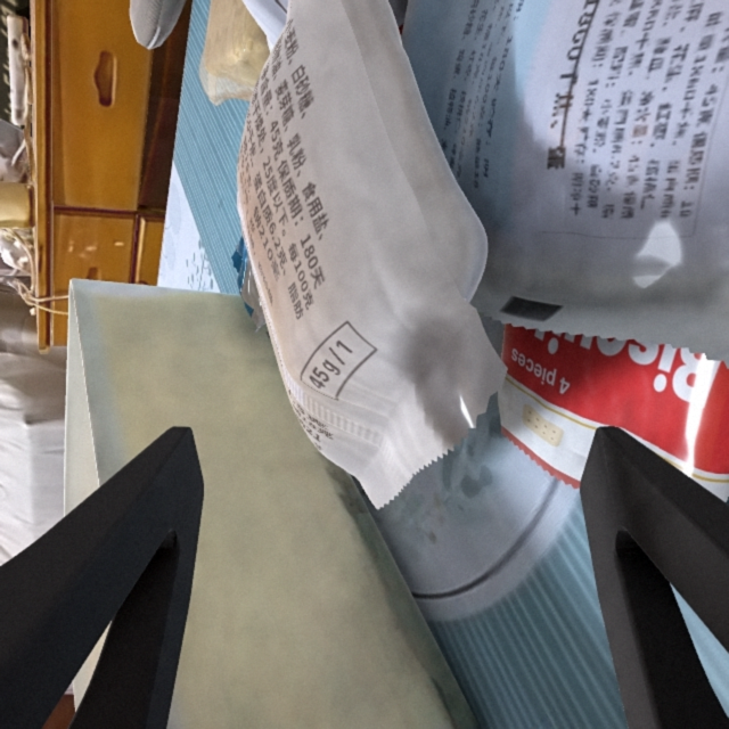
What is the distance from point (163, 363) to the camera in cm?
26.4

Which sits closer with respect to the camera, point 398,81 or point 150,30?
point 398,81

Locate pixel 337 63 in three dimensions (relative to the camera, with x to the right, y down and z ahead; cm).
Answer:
(-0.5, -5.9, 12.7)

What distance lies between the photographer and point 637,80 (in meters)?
0.095

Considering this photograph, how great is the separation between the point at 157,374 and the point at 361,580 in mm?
115

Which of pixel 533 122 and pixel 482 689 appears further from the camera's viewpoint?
pixel 482 689

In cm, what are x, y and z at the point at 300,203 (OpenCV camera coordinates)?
(-1.3, -3.2, 12.7)

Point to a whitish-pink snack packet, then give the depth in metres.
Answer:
(328, 240), 0.119 metres

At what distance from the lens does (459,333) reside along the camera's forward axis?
0.297 ft

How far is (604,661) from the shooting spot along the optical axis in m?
0.146

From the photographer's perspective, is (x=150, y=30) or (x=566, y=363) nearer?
(x=566, y=363)

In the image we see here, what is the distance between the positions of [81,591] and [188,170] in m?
0.436

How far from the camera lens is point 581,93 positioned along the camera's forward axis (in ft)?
0.337

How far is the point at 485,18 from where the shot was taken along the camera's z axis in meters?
0.134

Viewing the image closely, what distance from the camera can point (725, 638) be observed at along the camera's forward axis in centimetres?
6.4

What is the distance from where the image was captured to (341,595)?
20.4 centimetres

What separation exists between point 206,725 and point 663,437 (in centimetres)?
12.7

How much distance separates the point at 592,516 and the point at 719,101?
0.196 ft
